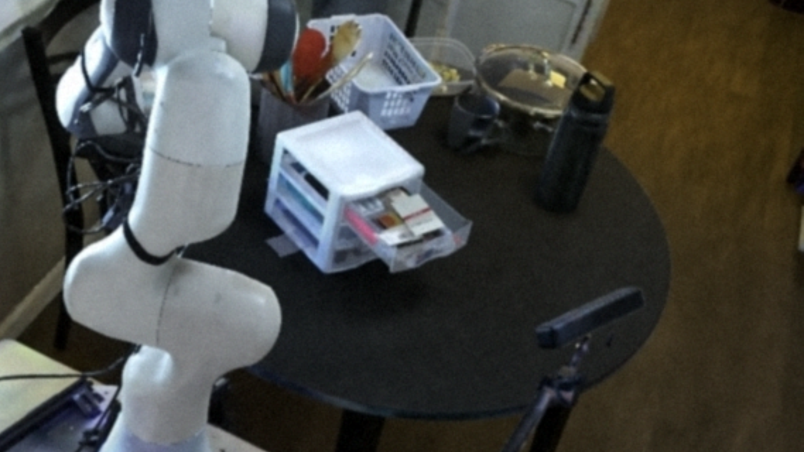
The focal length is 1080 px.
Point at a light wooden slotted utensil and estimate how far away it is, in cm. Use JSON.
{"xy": [344, 48], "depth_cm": 200.7}
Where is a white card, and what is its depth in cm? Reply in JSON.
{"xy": [414, 216], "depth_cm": 177.2}
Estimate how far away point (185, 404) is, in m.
1.30
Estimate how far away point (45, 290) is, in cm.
274.2
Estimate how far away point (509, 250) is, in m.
1.95
